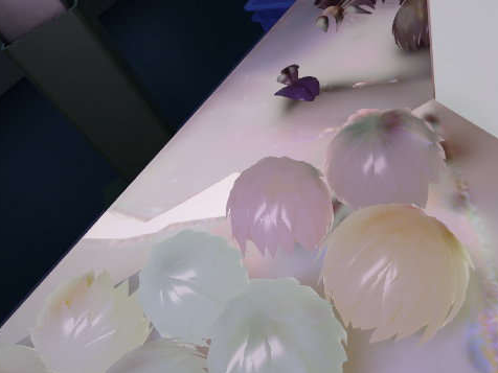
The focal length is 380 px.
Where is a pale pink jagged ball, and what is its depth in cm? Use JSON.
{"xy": [382, 155], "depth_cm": 20.0}
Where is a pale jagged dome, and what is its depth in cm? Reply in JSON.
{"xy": [256, 345], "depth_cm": 15.4}
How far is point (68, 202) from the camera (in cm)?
193.2
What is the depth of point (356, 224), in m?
0.178
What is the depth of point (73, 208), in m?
1.876
